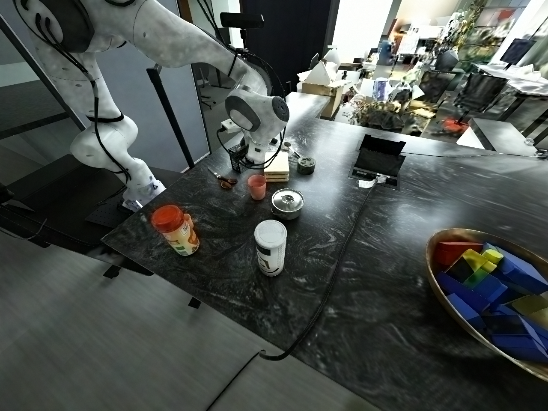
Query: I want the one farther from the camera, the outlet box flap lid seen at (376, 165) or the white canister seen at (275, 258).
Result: outlet box flap lid
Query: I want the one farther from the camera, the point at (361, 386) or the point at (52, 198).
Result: point at (52, 198)
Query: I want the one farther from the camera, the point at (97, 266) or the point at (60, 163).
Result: point at (97, 266)
